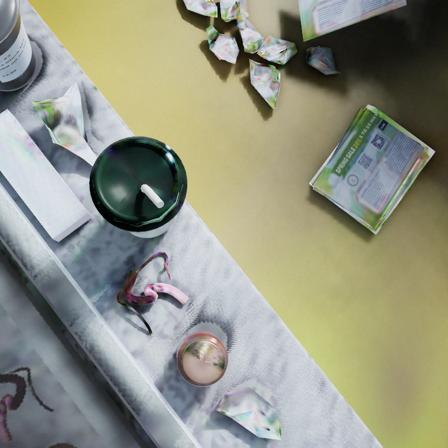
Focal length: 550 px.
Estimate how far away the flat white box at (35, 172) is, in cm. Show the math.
True size ≈ 4.3 cm
Edges: (14, 189), (49, 162)
Apparent size = √((49 − 14)² + (189 − 162)²) = 44 px
Distance = focal length × true size / apparent size = 550 × 4.3 / 44 = 53.8 cm
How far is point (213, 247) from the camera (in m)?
0.578
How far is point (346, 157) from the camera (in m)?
0.765
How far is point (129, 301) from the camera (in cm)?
54.9
